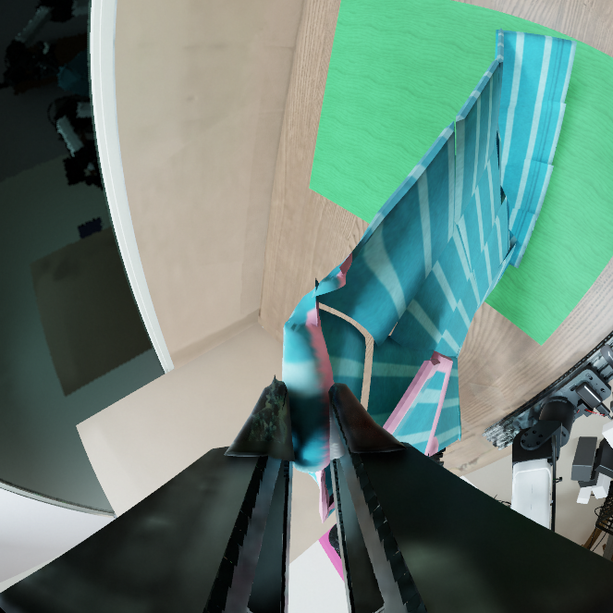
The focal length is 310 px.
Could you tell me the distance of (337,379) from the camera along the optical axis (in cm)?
11.3

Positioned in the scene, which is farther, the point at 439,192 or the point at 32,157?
the point at 32,157

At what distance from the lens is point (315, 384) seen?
70 millimetres

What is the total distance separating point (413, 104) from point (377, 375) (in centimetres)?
35.9

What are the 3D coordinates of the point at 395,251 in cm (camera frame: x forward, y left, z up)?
(10.7, -3.2, 2.0)

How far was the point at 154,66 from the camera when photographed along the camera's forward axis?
1.111 ft

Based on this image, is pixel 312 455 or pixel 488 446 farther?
pixel 488 446

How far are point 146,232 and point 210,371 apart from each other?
1.841ft

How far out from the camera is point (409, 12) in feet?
0.81

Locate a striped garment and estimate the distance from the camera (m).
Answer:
(427,284), 0.155 m

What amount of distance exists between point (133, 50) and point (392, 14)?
0.38 metres

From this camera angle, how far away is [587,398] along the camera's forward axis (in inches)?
12.42

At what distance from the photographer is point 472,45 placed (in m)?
0.23

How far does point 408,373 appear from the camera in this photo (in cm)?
16.9

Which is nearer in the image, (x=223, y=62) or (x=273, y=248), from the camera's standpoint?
(x=223, y=62)

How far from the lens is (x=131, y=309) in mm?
755

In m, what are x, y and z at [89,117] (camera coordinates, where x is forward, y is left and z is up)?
(0.375, 0.386, 0.322)

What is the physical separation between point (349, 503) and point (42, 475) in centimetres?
151.4
